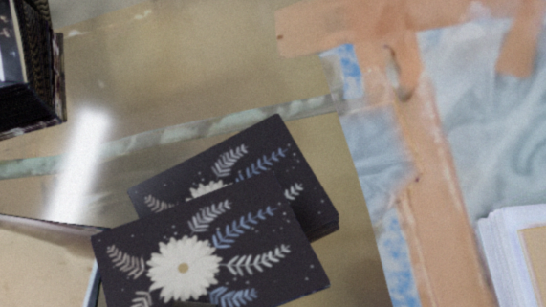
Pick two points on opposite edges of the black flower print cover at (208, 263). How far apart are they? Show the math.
Physical size ~ 17.2 cm
Opposite edges: (106, 302), (302, 228)
Apparent size = sqrt((302 - 106)**2 + (302 - 228)**2) = 210 px
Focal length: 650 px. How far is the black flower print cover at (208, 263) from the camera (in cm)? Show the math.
Depth = focal length * physical size / apparent size = 650 * 17.2 / 210 = 53.2 cm
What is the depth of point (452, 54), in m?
0.70
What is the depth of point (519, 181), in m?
0.65
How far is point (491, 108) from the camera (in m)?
0.68
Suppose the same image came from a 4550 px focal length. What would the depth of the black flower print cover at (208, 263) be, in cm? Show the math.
Depth = focal length * physical size / apparent size = 4550 * 17.2 / 210 = 372.7 cm
